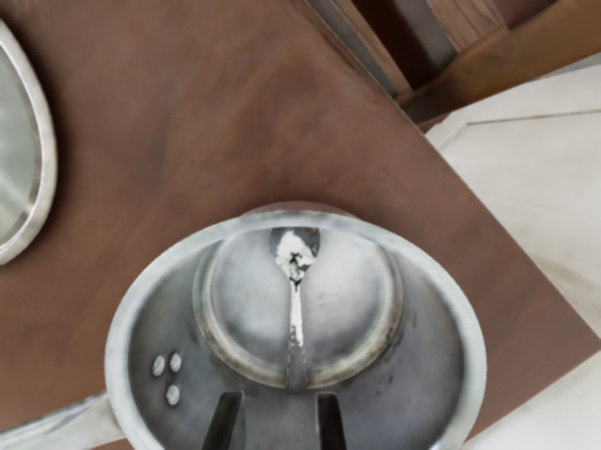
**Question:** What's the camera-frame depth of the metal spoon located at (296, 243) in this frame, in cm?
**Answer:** The camera sees the metal spoon located at (296, 243) at a depth of 18.1 cm.

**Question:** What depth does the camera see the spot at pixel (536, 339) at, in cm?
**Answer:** Seen from the camera, the spot at pixel (536, 339) lies at a depth of 21.0 cm.

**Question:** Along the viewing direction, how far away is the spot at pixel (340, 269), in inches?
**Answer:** The spot at pixel (340, 269) is at a depth of 7.4 in.

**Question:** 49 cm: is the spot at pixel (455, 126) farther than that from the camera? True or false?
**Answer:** True

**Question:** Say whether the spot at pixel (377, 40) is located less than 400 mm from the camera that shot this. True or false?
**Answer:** False

